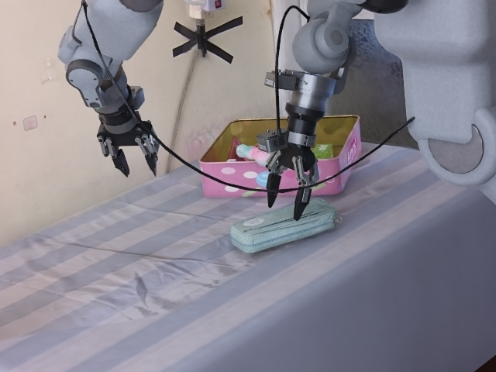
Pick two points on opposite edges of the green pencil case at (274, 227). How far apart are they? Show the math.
Physical span ~ 19.4 cm
Edges: (231, 241), (335, 209)
Apparent span = sqrt((335 - 231)**2 + (241 - 209)**2) = 109 px
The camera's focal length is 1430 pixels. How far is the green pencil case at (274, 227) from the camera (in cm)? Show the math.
Depth = focal length * physical span / apparent span = 1430 * 19.4 / 109 = 254.5 cm
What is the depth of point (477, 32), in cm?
211.9
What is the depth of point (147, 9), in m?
2.019
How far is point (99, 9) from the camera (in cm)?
204.8
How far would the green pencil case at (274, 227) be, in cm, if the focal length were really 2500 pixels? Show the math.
Depth = focal length * physical span / apparent span = 2500 * 19.4 / 109 = 445.0 cm
